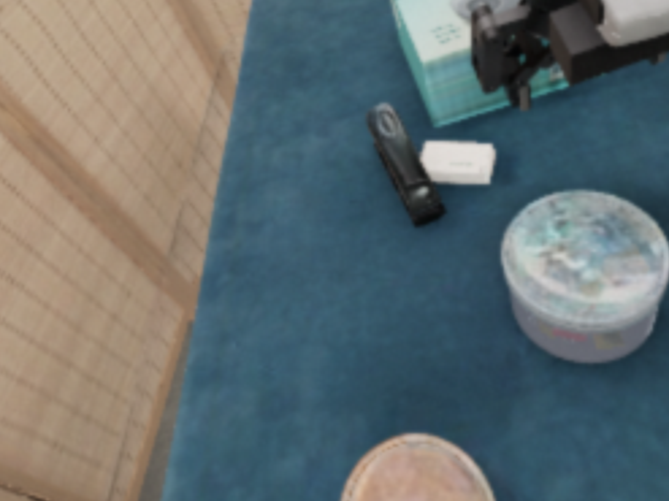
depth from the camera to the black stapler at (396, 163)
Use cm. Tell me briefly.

48.5 cm or so.

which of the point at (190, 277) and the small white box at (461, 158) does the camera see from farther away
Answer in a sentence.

The point at (190, 277) sits farther back.

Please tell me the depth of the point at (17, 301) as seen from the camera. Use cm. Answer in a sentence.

It's roughly 93.5 cm from the lens.

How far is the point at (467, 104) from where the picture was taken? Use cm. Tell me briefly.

Roughly 54.0 cm from the viewpoint.

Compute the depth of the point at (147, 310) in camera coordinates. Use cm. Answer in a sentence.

That's 126.1 cm.

